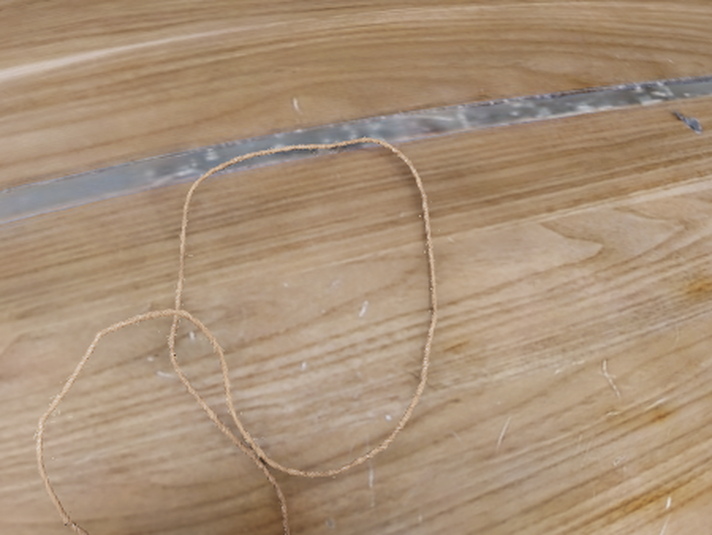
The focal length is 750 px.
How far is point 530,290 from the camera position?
0.390 m

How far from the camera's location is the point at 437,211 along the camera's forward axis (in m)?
0.404

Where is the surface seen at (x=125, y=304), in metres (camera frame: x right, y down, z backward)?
(-0.106, 0.017, -0.336)

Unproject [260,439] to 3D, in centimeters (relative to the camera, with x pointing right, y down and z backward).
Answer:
(-4.0, 7.4, -31.7)

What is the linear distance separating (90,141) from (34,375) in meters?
0.138

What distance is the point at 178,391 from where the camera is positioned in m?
0.319

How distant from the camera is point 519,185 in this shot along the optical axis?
1.402ft

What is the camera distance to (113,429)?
0.304 metres

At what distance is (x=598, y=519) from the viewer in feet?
1.090

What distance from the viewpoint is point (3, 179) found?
0.358m

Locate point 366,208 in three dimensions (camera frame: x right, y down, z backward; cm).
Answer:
(0.6, -3.1, -39.4)

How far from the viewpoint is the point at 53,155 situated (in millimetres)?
371

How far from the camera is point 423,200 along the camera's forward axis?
0.393 m
